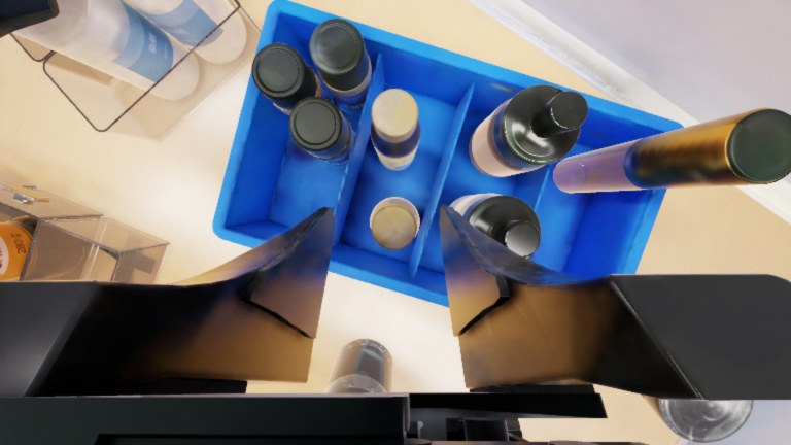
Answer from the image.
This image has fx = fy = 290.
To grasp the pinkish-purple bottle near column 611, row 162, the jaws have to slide right.
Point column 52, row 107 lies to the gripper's left.
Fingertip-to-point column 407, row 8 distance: 27.2 cm.
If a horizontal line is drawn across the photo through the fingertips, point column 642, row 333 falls below it.
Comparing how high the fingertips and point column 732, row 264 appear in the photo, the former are higher.
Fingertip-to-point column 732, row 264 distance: 42.2 cm.
